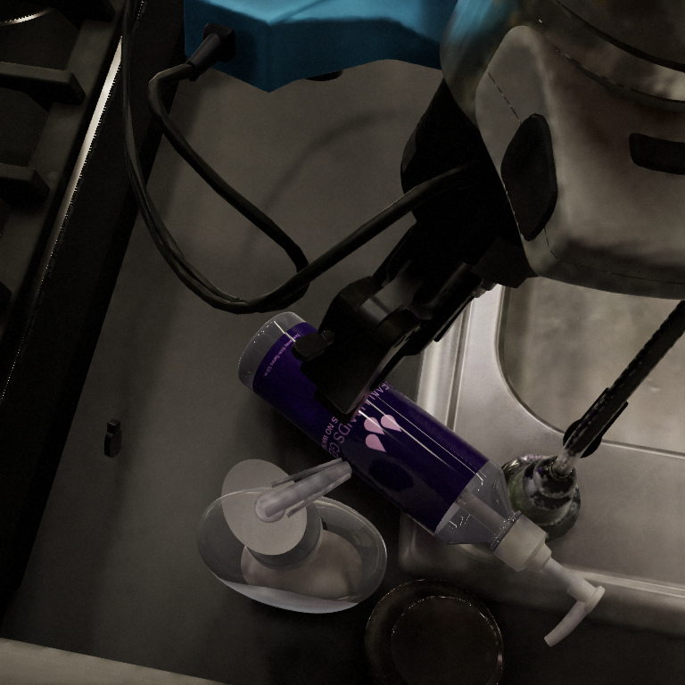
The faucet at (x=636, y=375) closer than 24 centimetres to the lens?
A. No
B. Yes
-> A
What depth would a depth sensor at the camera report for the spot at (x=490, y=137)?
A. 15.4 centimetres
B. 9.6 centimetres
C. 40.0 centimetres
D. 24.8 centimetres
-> D
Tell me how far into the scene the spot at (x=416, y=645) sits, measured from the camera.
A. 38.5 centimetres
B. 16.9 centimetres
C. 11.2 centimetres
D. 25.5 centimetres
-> A
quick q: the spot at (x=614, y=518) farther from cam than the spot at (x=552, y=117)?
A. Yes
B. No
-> A
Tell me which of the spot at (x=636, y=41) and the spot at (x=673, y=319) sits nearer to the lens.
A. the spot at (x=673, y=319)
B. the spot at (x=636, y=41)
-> B
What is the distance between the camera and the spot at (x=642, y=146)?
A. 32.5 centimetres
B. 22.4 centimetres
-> B
